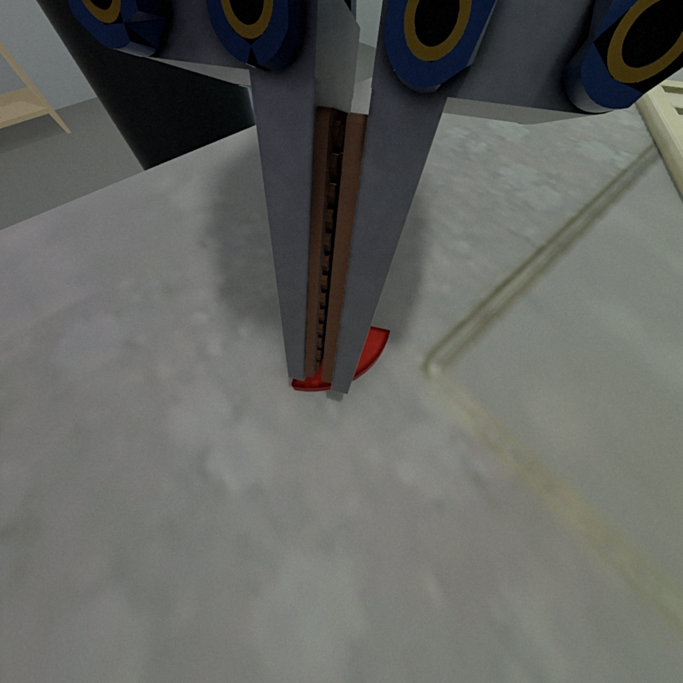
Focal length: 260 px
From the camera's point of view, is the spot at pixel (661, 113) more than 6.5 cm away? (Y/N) Y.
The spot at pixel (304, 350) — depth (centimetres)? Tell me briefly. About 6.2 cm.
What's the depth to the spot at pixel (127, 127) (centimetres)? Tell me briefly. The spot at pixel (127, 127) sits about 27.8 cm away.
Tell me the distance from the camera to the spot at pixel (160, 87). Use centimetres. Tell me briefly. About 24.5 cm from the camera.
